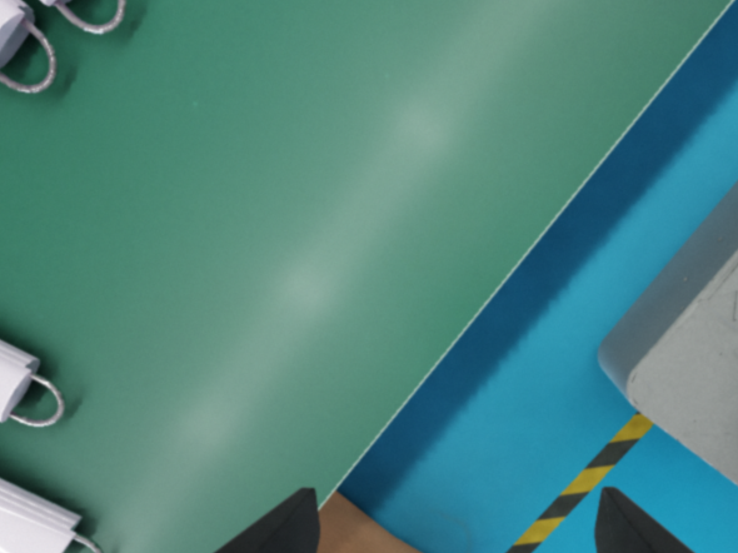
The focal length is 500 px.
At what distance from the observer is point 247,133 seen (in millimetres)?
279

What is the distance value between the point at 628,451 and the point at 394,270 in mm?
943

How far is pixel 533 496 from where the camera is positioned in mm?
1006

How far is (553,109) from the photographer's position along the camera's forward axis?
0.24 m

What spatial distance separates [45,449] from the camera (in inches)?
12.96

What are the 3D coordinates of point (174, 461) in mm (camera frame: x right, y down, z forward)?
(-111, 112, 313)

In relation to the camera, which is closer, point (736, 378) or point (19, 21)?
point (19, 21)

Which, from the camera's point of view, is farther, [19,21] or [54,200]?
[54,200]

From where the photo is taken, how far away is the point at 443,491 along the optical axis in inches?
41.22

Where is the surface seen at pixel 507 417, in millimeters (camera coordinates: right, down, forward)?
(297, 301, 998)

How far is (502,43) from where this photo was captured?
24.7cm

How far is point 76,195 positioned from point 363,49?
0.557 feet

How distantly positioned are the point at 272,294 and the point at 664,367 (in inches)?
25.58

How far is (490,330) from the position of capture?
0.98 m

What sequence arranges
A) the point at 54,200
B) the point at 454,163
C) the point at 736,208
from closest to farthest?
the point at 454,163, the point at 54,200, the point at 736,208

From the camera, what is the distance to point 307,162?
275 mm

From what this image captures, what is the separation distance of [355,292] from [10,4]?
0.657 feet
